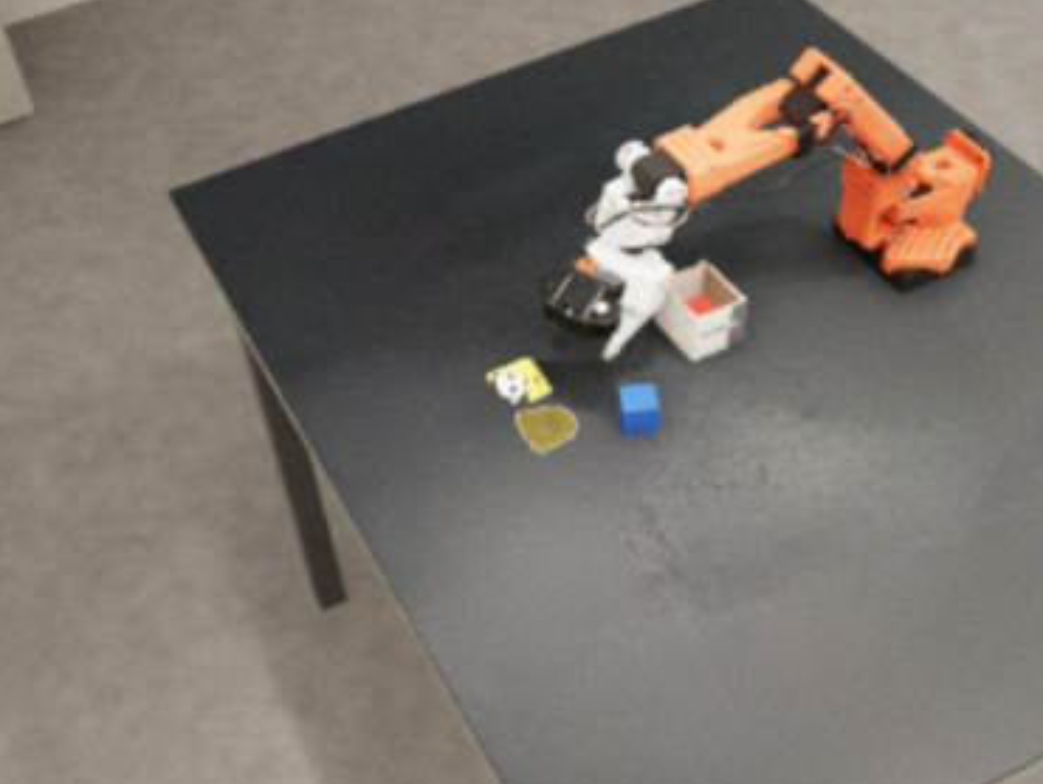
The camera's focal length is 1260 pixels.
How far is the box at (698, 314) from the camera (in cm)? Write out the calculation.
Actual size ≈ 6.9 cm
Edge pixels: (672, 341), (729, 283)
Size in pixels = sqrt((729 - 672)^2 + (341 - 283)^2) = 81 px
Depth = focal length * actual size / size in pixels = 1260 * 6.9 / 81 = 107.3 cm
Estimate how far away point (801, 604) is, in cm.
94.1
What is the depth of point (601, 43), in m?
1.42
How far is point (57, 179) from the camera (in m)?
2.58
